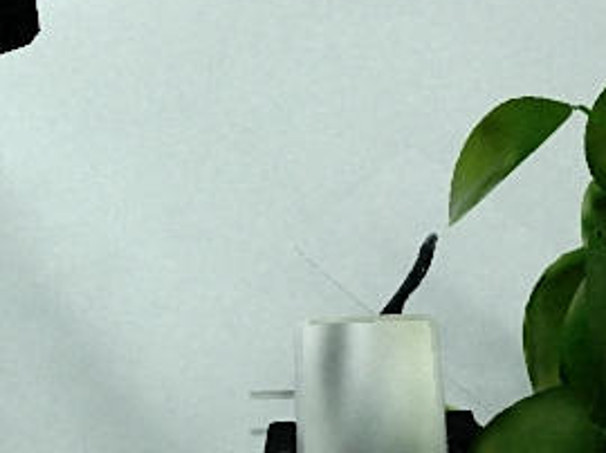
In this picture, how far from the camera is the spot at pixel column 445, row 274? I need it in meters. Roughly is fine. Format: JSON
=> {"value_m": 0.32}
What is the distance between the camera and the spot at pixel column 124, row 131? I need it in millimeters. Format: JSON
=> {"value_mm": 421}
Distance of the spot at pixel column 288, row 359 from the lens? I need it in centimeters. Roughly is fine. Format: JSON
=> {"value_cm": 30}
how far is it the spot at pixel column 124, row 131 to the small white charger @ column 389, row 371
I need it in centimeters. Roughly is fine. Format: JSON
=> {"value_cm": 33}
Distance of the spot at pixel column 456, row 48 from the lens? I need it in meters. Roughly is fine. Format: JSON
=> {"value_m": 0.45}
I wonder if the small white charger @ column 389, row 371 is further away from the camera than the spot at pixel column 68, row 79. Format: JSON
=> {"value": false}
